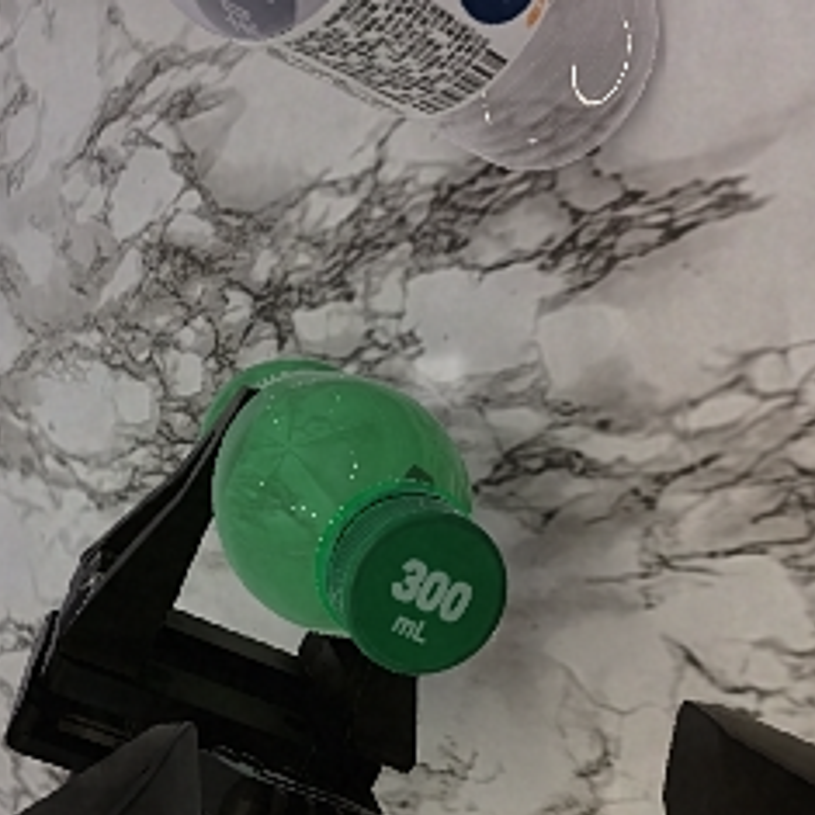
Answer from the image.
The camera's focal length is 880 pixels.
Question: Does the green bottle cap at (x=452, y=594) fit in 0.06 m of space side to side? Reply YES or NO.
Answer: YES.

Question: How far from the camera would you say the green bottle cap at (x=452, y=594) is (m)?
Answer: About 0.151 m.

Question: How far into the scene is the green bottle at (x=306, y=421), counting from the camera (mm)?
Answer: About 190 mm.

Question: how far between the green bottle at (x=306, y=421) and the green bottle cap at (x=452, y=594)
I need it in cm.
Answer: About 5.7 cm.

